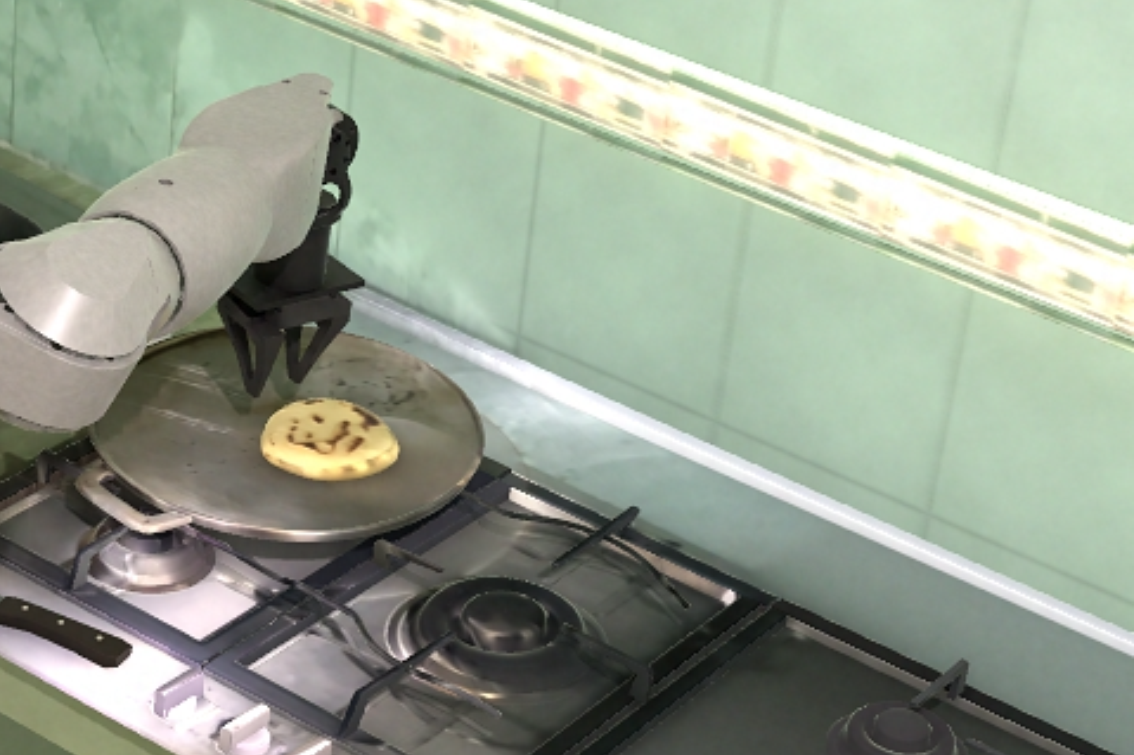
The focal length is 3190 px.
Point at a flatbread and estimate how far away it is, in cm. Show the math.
Location: (316, 439)
Endpoints: (261, 439), (394, 439)
Size in pixels = 394 - 261 = 133 px
Physical size: about 10.6 cm
Distance from the camera = focal length * physical size / size in pixels = 3190 * 10.6 / 133 = 254.2 cm
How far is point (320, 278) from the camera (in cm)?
246.0
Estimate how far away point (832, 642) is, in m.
2.42
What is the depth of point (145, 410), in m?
2.56
